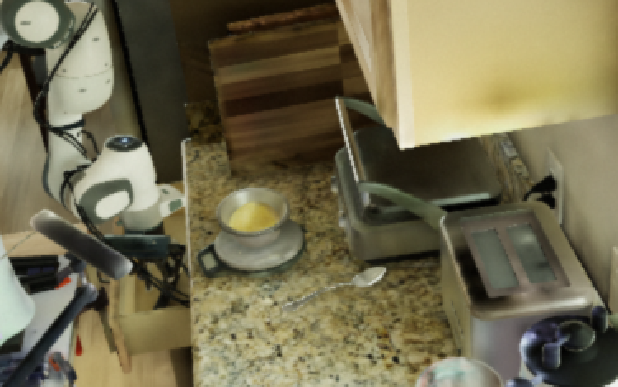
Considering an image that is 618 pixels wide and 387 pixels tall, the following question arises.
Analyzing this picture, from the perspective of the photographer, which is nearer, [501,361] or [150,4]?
[501,361]

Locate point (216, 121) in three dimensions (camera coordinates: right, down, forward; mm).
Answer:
(-202, -159, 2296)

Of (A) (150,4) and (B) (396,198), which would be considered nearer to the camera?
(B) (396,198)

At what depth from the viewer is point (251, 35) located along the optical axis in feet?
6.670

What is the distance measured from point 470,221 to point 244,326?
431mm

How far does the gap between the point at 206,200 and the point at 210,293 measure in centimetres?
30.4

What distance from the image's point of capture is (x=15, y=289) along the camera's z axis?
191.3 centimetres

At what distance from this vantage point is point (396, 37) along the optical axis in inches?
49.94

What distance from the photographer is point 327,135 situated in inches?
85.64

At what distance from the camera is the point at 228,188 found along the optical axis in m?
2.173

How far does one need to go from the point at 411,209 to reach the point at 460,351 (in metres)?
0.281

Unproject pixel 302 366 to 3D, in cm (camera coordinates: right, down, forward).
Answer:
(-1.1, 28.1, 171.6)

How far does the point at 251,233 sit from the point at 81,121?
0.375m

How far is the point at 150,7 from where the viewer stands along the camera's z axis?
218.4 centimetres

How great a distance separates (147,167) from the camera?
1929mm

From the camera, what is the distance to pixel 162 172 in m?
2.407

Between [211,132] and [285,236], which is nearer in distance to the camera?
[285,236]

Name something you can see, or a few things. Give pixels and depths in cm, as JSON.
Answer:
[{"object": "silver spoon", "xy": [376, 272], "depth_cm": 187.8}, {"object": "silver bowl", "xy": [229, 201], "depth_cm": 197.5}]
